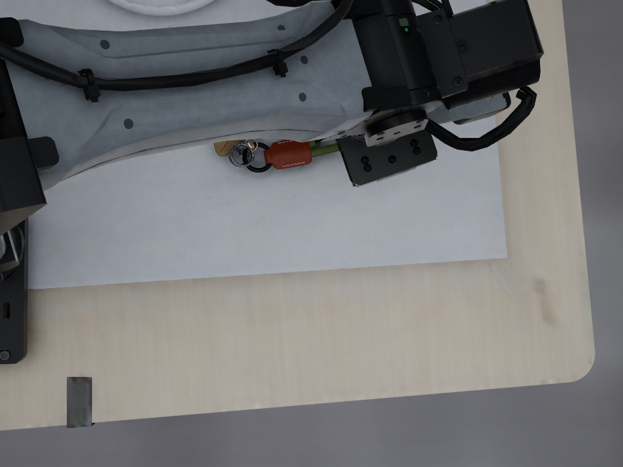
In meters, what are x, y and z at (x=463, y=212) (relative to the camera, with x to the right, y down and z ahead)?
(0.135, -0.019, 0.758)

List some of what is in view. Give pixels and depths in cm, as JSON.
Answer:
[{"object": "keychain", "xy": [280, 154], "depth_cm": 74.2}]

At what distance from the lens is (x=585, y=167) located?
1418 mm

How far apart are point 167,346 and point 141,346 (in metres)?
0.02

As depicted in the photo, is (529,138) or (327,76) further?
(529,138)

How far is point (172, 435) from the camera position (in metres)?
1.36

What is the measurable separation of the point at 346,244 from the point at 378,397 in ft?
0.46

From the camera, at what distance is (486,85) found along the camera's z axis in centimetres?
52.4

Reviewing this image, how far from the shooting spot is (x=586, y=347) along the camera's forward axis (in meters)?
0.78

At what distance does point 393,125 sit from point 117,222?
36.2cm

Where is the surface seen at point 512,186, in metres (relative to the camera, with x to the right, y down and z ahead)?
(0.183, -0.043, 0.782)

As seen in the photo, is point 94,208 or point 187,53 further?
point 94,208

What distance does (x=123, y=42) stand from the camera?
35.2 cm

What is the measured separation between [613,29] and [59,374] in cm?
109.9

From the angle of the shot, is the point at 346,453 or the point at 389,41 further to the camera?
the point at 346,453

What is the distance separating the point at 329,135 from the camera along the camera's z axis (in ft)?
1.48

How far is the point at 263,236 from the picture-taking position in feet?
2.46

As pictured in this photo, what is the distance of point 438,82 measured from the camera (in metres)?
0.50
